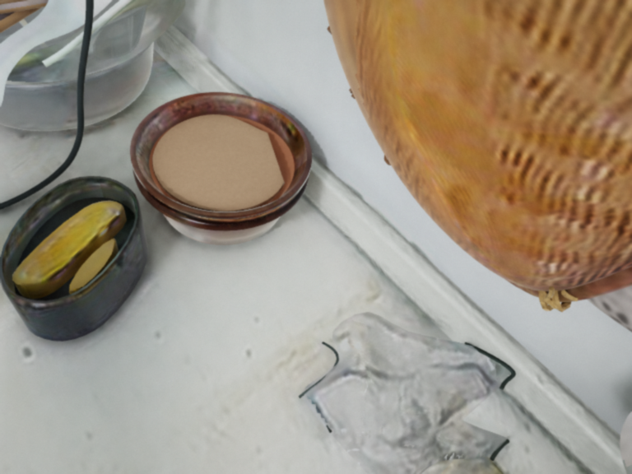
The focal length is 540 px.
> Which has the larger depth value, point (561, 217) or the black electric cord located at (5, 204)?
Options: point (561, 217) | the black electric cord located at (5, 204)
the black electric cord located at (5, 204)
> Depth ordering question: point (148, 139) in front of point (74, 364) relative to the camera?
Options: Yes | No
No
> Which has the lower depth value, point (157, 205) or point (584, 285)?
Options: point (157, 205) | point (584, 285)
point (584, 285)
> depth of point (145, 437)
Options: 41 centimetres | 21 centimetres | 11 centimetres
41 centimetres
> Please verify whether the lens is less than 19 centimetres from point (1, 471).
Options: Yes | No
No
